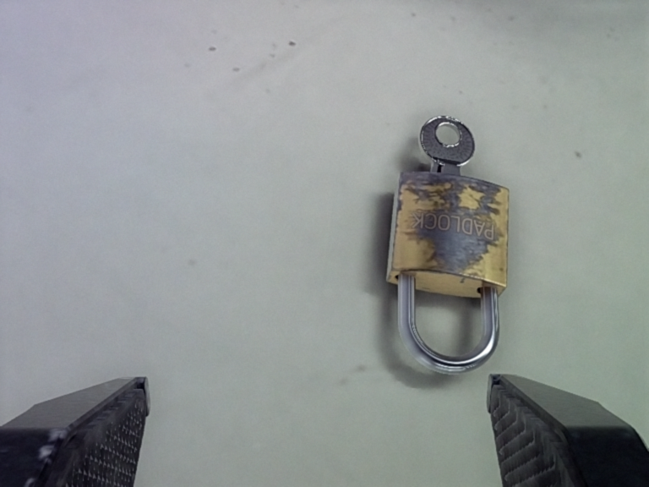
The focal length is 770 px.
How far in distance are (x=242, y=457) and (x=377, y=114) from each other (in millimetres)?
86

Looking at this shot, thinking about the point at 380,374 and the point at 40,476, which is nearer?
the point at 40,476

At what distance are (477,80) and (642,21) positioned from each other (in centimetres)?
5.6

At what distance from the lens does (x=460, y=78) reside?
193 mm

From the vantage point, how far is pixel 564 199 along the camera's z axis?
18.3 centimetres

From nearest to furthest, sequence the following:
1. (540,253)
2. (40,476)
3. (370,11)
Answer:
(40,476) < (540,253) < (370,11)

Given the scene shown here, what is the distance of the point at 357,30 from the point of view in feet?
0.637

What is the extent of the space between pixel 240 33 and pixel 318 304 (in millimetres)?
72

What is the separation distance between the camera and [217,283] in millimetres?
161

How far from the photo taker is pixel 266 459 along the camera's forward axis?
148 millimetres

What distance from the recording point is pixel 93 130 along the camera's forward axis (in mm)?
171

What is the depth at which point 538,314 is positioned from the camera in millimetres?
169

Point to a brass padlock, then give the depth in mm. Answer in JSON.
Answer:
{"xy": [449, 231], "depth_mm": 161}

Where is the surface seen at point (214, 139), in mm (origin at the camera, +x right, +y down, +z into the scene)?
(-25, -24, 175)

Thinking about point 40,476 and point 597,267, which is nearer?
point 40,476

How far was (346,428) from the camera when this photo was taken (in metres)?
0.152

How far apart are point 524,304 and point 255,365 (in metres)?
0.061

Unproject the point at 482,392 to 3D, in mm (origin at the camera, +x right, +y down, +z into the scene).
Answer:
(33, 31, 160)
